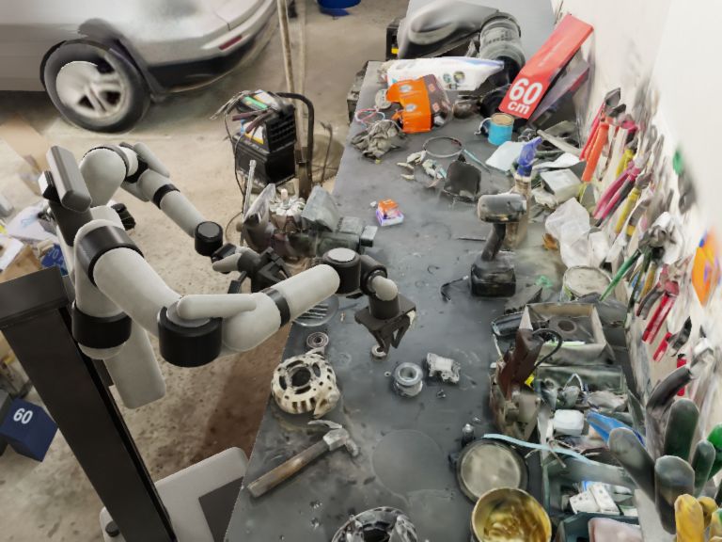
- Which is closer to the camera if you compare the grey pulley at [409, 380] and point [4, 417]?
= grey pulley at [409, 380]
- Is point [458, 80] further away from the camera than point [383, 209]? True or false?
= True
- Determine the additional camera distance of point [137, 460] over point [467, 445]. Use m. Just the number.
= 0.38
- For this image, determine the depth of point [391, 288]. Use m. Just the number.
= 1.12
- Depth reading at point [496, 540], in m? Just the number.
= 1.02
